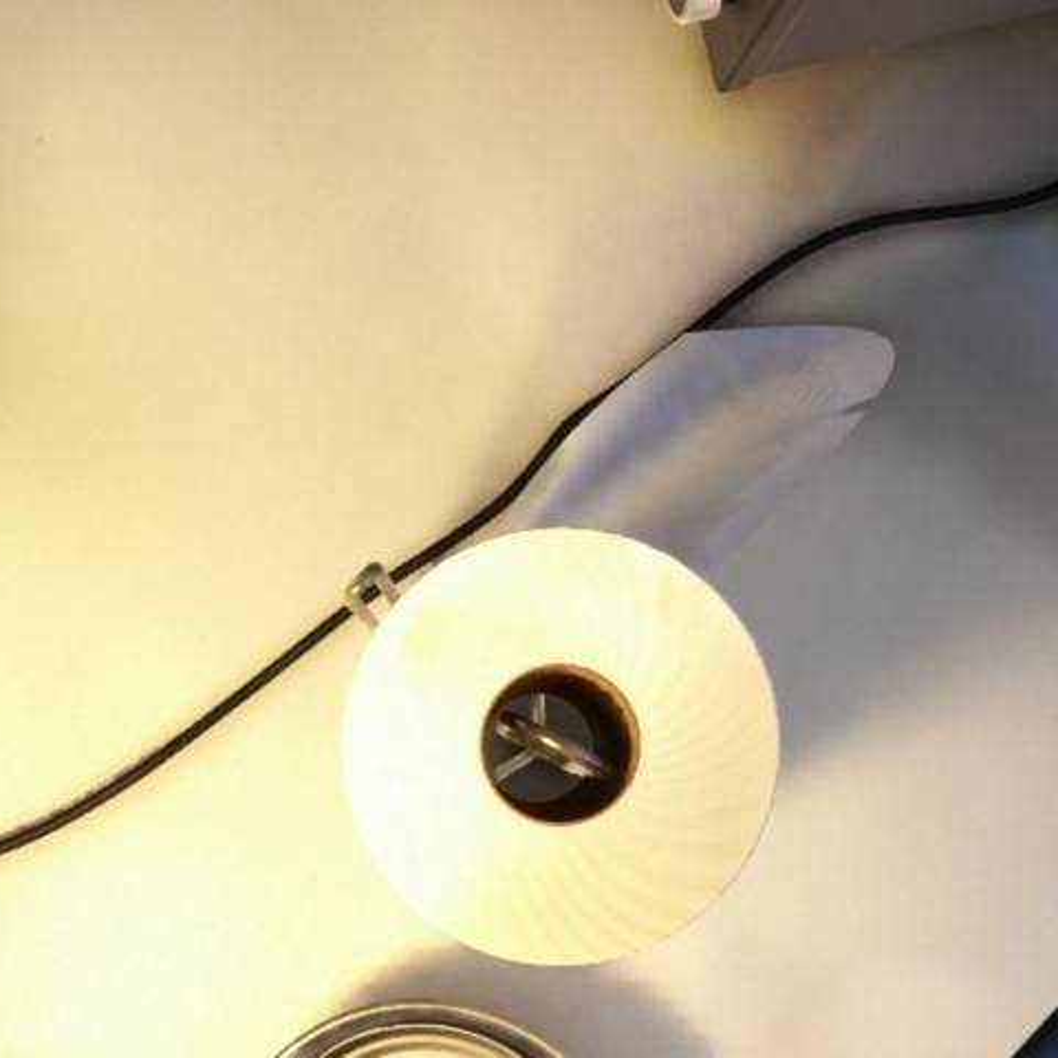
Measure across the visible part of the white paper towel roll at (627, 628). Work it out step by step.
Physical size: about 9.1 cm
Edges: (426, 573), (766, 666)
Size in the image = sqrt((766 - 426)^2 + (666 - 573)^2) = 352 px
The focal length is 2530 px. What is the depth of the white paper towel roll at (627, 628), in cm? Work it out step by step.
Distance = focal length * physical size / size in the image = 2530 * 9.1 / 352 = 65.4 cm
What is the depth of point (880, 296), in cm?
94.0
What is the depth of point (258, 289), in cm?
96.7
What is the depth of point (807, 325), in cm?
94.2
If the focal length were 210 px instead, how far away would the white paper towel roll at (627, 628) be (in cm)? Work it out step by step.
Distance = focal length * physical size / size in the image = 210 * 9.1 / 352 = 5.4 cm
